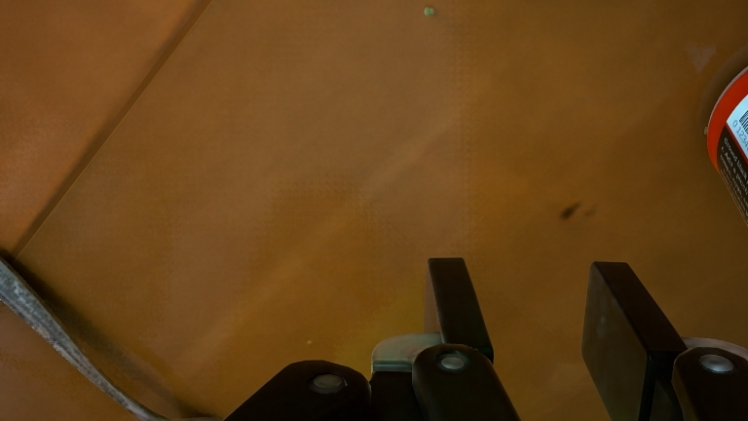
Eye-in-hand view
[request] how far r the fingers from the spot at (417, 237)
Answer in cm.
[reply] 11.4cm
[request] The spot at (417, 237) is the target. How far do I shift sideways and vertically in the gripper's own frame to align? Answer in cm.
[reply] Left: 1.5cm / down: 2.8cm
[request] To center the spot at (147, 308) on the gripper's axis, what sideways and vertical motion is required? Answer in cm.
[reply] Left: 10.9cm / down: 5.9cm
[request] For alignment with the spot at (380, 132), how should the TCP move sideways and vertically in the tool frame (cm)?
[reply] Left: 2.8cm / up: 1.1cm
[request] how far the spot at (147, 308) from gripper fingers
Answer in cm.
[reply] 17.3cm
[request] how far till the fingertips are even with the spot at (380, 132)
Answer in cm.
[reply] 9.4cm
